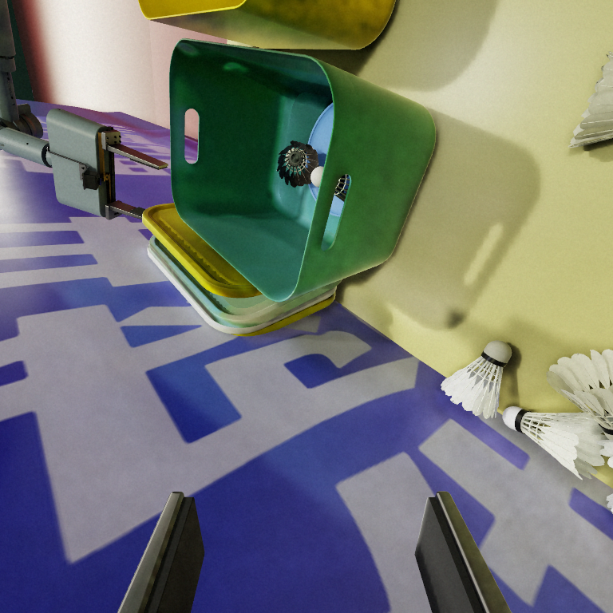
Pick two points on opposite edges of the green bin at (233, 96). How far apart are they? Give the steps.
Physical size: about 24.3 cm
Edges: (235, 269), (319, 59)
Size in pixels = sqrt((319 - 235)^2 + (269 - 59)^2) = 226 px
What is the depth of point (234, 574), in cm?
20.6
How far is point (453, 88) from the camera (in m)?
0.353
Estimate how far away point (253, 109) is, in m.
0.516
